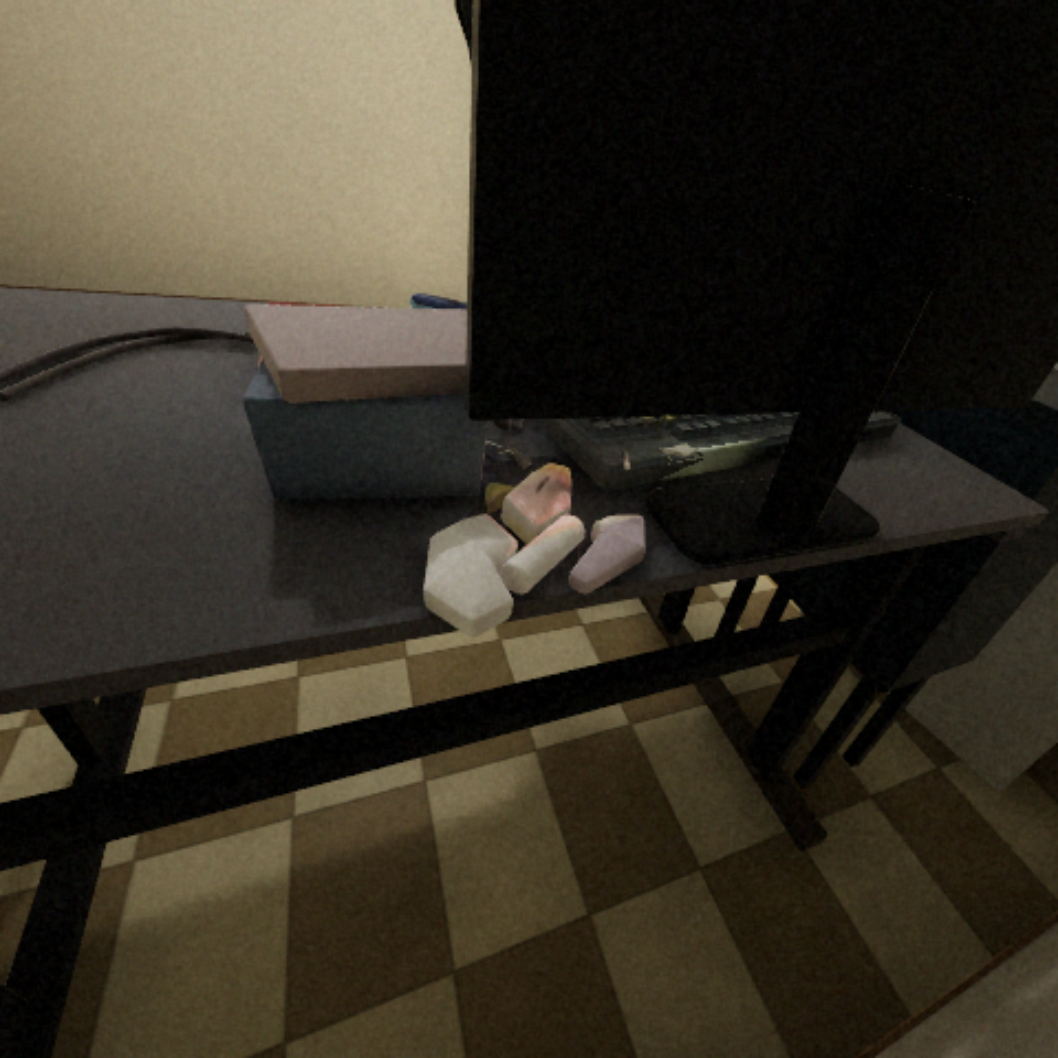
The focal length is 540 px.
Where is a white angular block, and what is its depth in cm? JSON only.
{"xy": [479, 587], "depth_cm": 33.1}
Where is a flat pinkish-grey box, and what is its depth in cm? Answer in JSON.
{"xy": [353, 364], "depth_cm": 34.4}
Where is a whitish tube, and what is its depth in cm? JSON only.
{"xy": [516, 571], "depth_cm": 34.9}
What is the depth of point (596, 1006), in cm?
77.9
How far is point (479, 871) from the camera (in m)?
0.891
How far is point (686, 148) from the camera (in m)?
0.266
